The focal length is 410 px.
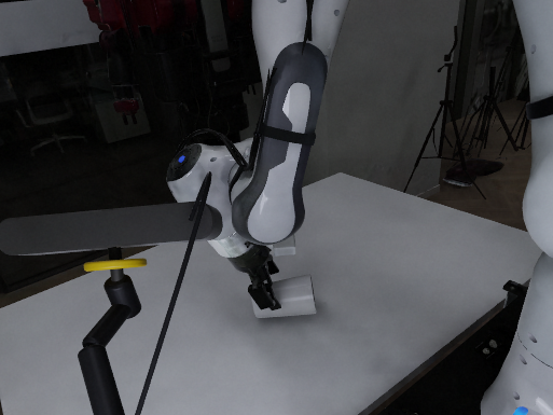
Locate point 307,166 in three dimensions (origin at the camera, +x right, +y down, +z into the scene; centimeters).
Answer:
(17.7, -17.0, 247.7)

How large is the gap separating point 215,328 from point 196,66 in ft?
4.693

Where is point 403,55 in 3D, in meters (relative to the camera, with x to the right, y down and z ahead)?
(0.689, -0.754, 2.407)

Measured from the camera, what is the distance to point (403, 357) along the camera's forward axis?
0.701 metres

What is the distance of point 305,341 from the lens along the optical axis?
768 mm

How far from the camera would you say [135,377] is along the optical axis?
2.385ft

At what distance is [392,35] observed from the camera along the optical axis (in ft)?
7.605

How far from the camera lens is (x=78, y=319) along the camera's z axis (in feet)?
3.004

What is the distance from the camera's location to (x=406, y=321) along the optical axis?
788 millimetres

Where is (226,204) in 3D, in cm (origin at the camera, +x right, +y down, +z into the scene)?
(-7.7, 1.2, 62.5)

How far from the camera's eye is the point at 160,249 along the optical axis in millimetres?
1183

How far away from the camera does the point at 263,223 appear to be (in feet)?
1.755

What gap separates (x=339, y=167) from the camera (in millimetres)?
2361

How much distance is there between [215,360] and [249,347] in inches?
2.81
